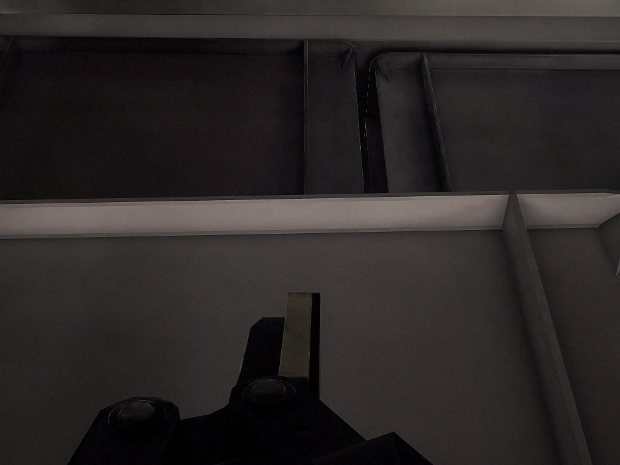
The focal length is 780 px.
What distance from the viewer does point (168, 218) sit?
29.4 centimetres

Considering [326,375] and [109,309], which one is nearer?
[326,375]

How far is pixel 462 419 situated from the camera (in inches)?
9.54

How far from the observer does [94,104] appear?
0.728m

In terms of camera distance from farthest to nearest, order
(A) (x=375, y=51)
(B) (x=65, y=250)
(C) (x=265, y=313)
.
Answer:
(A) (x=375, y=51)
(B) (x=65, y=250)
(C) (x=265, y=313)

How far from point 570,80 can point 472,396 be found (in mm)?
615

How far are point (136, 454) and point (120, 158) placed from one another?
0.601 meters

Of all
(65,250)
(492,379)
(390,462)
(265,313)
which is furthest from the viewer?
(65,250)

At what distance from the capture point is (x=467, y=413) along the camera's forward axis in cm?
24.4

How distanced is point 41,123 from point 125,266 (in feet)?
1.535

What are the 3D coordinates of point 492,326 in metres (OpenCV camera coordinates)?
(0.062, 0.032, 0.267)

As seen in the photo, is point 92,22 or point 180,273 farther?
point 92,22

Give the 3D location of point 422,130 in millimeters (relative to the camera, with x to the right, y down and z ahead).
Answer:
(105, -95, 729)

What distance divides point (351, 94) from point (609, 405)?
0.539m

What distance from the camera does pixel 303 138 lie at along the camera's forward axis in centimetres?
70.1

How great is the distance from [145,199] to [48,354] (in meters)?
0.066

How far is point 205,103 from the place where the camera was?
732mm

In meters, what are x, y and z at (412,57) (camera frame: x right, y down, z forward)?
(0.104, -0.177, 0.791)

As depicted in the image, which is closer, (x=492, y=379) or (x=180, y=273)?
(x=492, y=379)

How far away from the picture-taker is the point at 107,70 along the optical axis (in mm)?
765

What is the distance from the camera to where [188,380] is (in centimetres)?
25.4

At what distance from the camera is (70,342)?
265 millimetres

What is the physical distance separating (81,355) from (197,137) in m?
0.456
